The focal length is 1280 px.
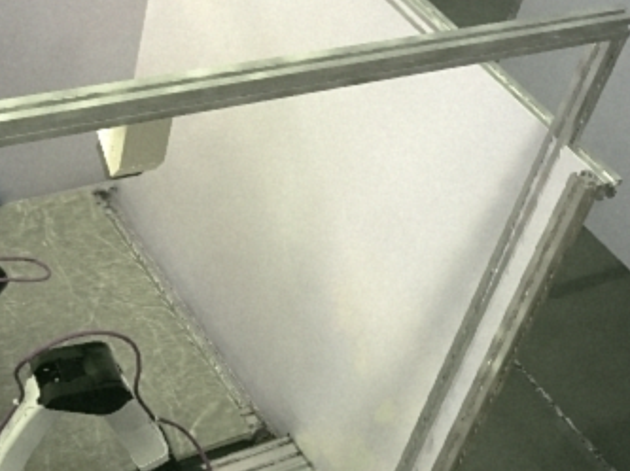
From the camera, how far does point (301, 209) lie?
7.123ft

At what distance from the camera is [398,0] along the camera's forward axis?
1.848m

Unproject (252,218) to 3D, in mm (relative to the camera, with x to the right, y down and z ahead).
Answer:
(-113, -31, 2313)

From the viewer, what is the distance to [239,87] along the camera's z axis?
4.025ft

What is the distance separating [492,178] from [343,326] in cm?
48.4

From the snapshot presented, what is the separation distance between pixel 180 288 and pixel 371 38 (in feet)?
2.876

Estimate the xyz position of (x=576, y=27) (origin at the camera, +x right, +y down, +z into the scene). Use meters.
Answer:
(0.296, -0.236, 1.474)

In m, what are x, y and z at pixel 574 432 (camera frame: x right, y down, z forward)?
(0.668, 0.509, 3.348)

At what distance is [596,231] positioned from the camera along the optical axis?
3105mm

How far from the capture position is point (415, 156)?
188.7cm

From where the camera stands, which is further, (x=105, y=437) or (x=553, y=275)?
(x=105, y=437)

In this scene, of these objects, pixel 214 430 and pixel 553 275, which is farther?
pixel 214 430

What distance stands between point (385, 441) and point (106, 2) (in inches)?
38.82

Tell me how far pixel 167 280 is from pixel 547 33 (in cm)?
132.3

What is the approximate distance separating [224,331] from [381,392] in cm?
50.0

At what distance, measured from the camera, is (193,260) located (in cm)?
253.6

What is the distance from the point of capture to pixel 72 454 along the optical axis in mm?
2165

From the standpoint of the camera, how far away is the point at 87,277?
2.497m

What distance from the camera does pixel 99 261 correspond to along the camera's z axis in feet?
8.323

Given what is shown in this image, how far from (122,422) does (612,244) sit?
1557mm
